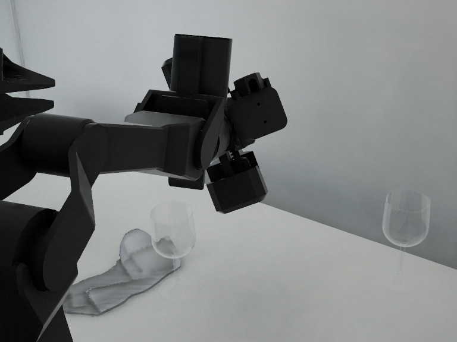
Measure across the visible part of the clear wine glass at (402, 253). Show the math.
Real size ≈ 14.1 cm
Endpoints: (398, 293), (409, 188)
Apparent size = √((409 - 398)² + (293 - 188)²) = 106 px
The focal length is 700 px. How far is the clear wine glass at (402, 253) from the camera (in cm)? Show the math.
Depth = focal length × real size / apparent size = 700 × 14.1 / 106 = 93.1 cm
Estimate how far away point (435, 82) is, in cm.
105.4
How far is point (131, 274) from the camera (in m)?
0.959
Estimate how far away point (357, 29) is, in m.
1.088
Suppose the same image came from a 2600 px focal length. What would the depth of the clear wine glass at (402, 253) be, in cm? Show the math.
Depth = focal length × real size / apparent size = 2600 × 14.1 / 106 = 345.8 cm
